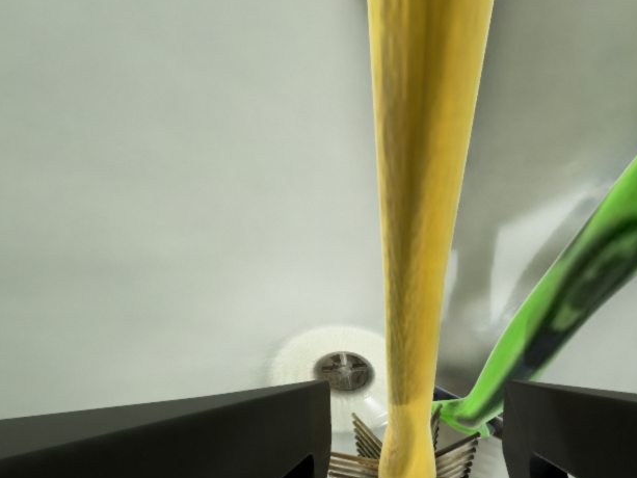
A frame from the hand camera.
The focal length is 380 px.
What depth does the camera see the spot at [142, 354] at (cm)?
About 11.9 centimetres.

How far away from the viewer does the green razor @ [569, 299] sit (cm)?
Somewhere near 6.4 centimetres.

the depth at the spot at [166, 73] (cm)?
Estimated at 6.3 centimetres.

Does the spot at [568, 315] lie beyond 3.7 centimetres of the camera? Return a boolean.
true

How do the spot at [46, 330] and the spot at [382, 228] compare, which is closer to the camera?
I'd say the spot at [382, 228].

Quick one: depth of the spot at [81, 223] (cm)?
It's 8.3 centimetres away.

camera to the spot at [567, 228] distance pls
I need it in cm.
I'd estimate 8.0 centimetres.

